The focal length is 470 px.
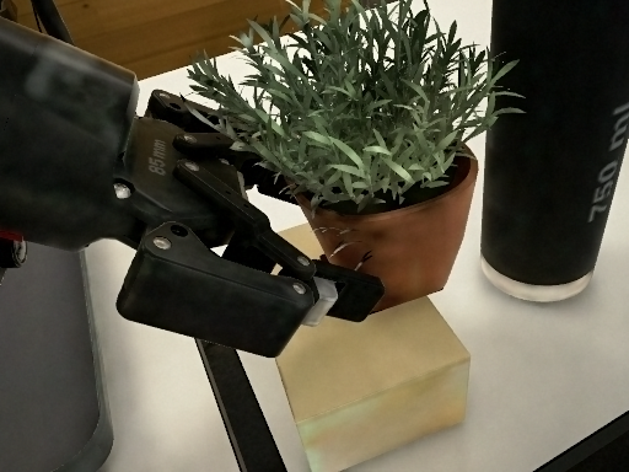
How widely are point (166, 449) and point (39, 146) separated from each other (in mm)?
186

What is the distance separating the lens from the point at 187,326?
15.2 centimetres

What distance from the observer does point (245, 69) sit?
735 mm

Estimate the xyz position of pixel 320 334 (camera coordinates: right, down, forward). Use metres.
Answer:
(0.003, 0.051, 0.242)

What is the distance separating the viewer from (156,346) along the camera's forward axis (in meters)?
0.32

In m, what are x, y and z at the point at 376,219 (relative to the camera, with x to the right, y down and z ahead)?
(0.024, -0.007, 0.186)

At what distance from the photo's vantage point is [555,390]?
0.855ft

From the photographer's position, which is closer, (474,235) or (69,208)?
(69,208)

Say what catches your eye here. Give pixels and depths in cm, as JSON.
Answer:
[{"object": "potted plant", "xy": [397, 170], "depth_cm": 17.6}]

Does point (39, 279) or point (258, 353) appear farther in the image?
point (39, 279)

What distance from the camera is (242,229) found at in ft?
0.58

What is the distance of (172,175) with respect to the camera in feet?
0.60

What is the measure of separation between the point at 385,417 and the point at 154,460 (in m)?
0.13

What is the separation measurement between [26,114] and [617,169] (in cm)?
27.0

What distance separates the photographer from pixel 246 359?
1.016 feet

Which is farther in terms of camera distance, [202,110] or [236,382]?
[236,382]

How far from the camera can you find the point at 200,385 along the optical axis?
0.950 feet

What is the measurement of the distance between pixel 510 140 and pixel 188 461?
0.24 metres
